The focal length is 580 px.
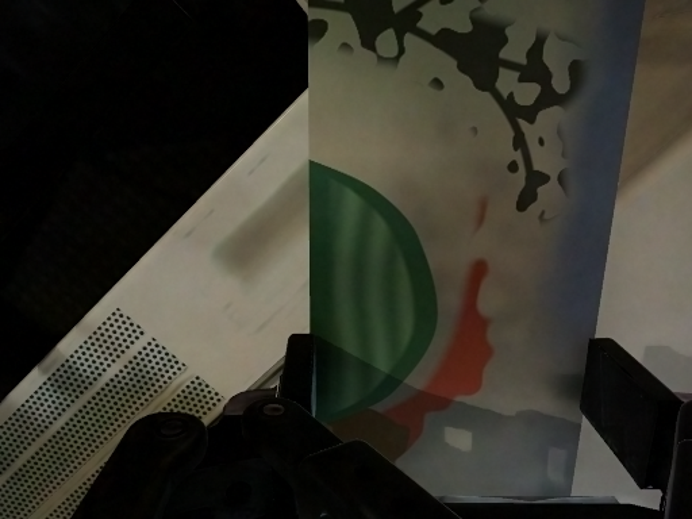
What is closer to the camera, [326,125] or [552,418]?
[326,125]

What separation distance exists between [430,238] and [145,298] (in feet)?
0.974

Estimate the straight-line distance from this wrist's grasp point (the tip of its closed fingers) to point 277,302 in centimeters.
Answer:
24.2

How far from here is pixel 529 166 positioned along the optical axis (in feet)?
0.467

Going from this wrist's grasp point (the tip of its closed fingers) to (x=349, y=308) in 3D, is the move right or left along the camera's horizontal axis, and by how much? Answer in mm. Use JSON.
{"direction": "left", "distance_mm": 27}

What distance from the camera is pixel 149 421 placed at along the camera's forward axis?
108mm

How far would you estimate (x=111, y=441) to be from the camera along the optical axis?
0.430m

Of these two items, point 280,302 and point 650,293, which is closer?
point 650,293

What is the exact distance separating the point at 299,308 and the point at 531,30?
291 millimetres

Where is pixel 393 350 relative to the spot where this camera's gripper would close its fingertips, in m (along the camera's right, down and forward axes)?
(-0.015, -0.004, -0.013)

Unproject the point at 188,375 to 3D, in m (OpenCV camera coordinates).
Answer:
(-0.112, 0.082, 0.414)

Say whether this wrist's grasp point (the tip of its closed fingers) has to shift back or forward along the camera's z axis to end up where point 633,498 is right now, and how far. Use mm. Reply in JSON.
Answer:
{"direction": "forward", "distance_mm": 76}

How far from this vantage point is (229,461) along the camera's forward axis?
107 millimetres

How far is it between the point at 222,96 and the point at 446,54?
87.0cm

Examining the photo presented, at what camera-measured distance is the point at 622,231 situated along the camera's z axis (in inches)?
8.34

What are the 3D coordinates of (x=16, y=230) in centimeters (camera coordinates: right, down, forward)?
(-56.6, -5.0, 100.4)

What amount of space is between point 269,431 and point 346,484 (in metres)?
0.025

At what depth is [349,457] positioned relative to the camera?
0.091 meters

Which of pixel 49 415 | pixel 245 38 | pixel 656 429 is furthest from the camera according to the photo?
pixel 245 38

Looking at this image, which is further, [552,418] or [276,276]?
[276,276]

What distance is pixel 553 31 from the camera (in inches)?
5.25

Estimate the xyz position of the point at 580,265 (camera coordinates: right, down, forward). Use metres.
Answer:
(0.060, 0.002, 0.150)

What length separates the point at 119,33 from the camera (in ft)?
2.681

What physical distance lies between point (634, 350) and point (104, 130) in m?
0.926

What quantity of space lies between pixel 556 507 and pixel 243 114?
3.047 feet

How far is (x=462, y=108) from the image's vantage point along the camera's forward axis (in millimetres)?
138

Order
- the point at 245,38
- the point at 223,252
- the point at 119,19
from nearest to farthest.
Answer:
the point at 223,252 < the point at 119,19 < the point at 245,38
